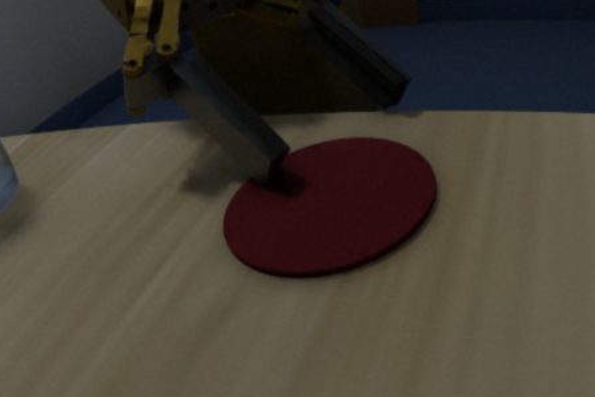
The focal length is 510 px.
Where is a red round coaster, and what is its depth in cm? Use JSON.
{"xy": [326, 209], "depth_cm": 20.1}
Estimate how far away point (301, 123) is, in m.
0.280
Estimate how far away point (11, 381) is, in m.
0.160
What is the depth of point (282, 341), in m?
0.156
